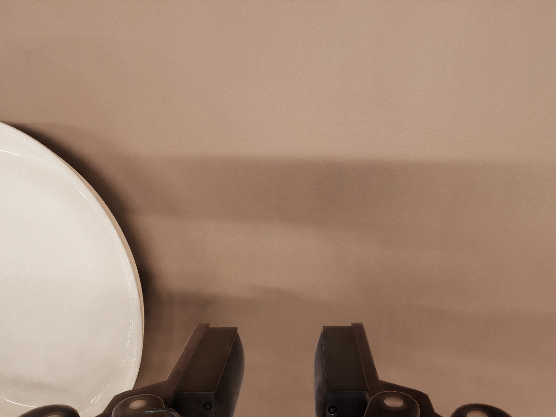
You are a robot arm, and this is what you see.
Q: left or right of the gripper, the spot at pixel (114, 40)?
a) left b) right
A: a) left
Q: How far left or right, up or down, and forward or back must the fingertips move to reach the spot at pixel (304, 127)?
a) right by 8 millimetres, up by 79 millimetres and forward by 69 millimetres b) right by 8 millimetres, down by 79 millimetres and forward by 69 millimetres
A: a) right by 8 millimetres, up by 79 millimetres and forward by 69 millimetres
Q: In 3D, how far are the fingertips from the spot at pixel (463, 356)?
a) 167 millimetres b) 106 millimetres
A: b) 106 millimetres
Q: What's the z-distance of the spot at pixel (114, 40) from the camera?
a) 448 millimetres b) 127 millimetres c) 239 millimetres
A: c) 239 millimetres
